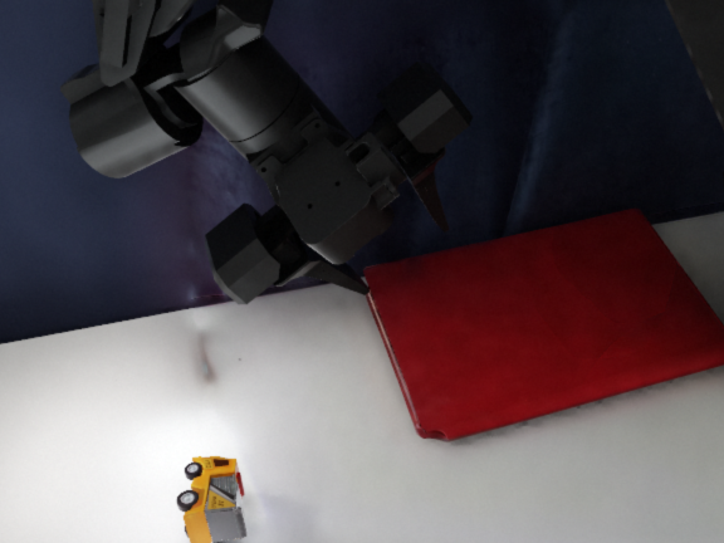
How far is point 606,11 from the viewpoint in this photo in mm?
675

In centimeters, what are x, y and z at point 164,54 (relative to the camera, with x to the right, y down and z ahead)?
(-11.4, -12.5, 56.0)

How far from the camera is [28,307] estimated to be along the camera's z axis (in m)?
0.746

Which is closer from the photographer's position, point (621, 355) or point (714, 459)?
point (714, 459)

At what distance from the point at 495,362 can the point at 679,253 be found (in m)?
0.187

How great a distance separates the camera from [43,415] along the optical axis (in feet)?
2.110

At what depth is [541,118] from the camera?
0.692 metres

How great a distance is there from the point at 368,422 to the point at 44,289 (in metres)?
0.291

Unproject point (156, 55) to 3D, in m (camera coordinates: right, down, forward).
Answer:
(-0.119, -0.125, 0.566)

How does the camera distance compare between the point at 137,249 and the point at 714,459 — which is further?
the point at 137,249

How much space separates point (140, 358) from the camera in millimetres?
677

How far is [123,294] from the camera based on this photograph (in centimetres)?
75.2

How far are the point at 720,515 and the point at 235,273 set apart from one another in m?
0.311

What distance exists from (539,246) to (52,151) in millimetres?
346

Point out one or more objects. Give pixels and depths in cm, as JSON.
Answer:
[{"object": "red notebook", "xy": [614, 314], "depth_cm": 62.7}]

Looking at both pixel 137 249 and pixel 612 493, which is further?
pixel 137 249

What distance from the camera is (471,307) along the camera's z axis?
645mm

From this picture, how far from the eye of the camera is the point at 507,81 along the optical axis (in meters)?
0.692
